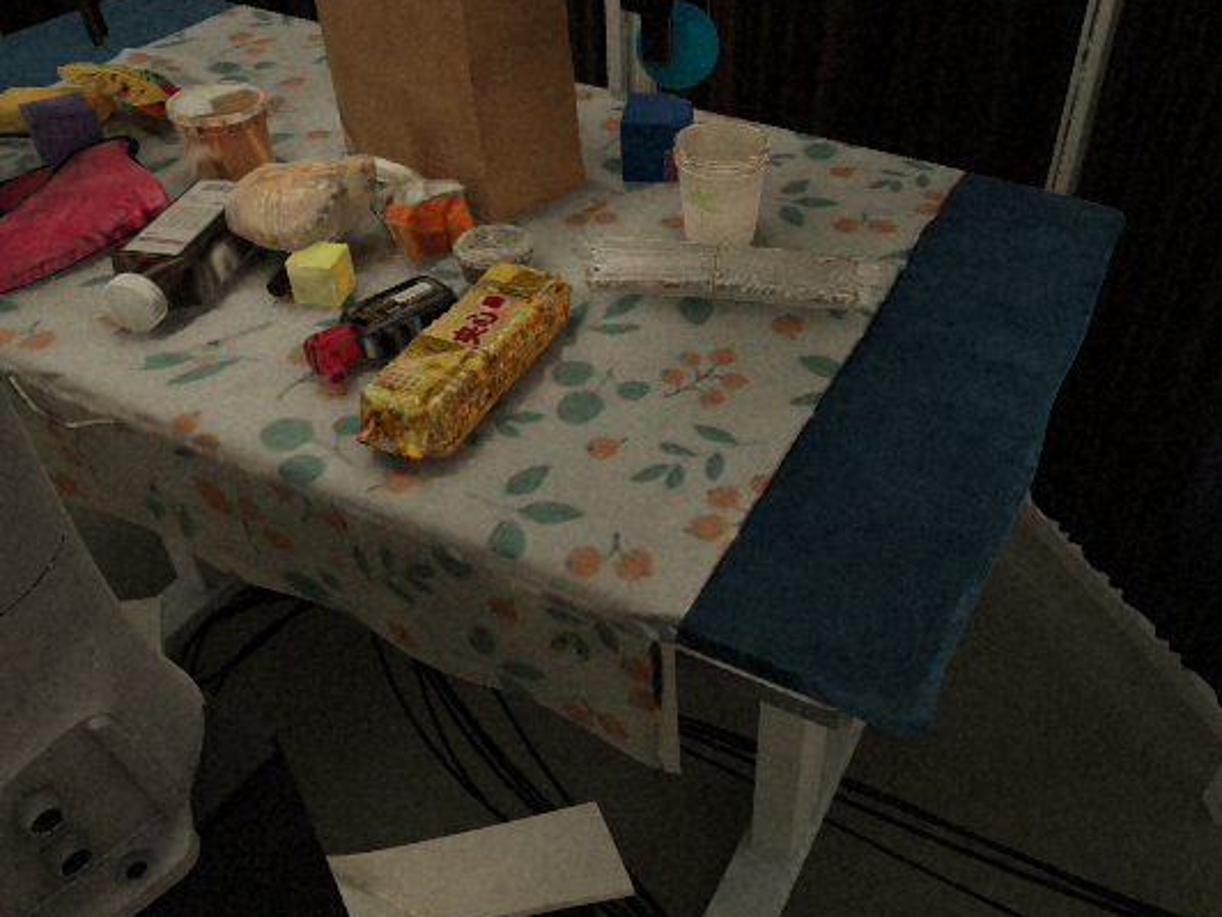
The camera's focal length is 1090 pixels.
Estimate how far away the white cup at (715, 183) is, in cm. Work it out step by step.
Real size ≈ 6.3 cm
Edges: (679, 183), (762, 183)
Size in pixels = 762 - 679 = 83 px
Depth = focal length × real size / size in pixels = 1090 × 6.3 / 83 = 82.7 cm
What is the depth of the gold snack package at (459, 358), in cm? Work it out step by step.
Real size ≈ 6.3 cm
Edges: (426, 329), (500, 394)
Size in pixels = √((500 - 426)² + (394 - 329)²) = 98 px
Depth = focal length × real size / size in pixels = 1090 × 6.3 / 98 = 70.1 cm
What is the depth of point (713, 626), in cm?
58.1
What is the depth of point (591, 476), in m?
0.668
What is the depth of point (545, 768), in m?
1.316
